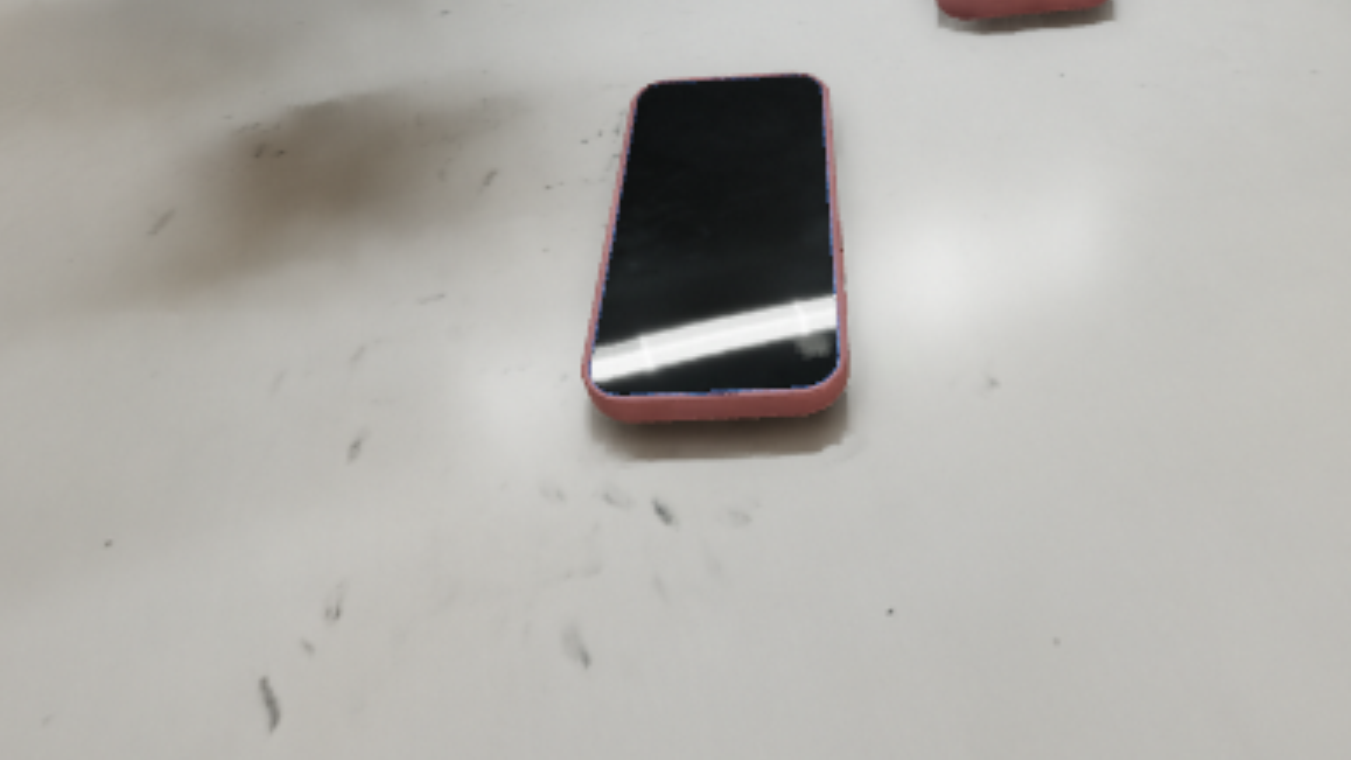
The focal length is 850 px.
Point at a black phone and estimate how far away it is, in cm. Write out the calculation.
Pixel: (691, 246)
Endpoints: (612, 242), (832, 230)
Span in the image = sqrt((832 - 612)^2 + (242 - 230)^2) = 220 px
Real span: about 6.9 cm
Distance from the camera = focal length * real span / span in the image = 850 * 6.9 / 220 = 26.7 cm
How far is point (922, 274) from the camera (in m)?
0.267
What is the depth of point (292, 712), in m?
0.193
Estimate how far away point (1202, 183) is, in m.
0.286
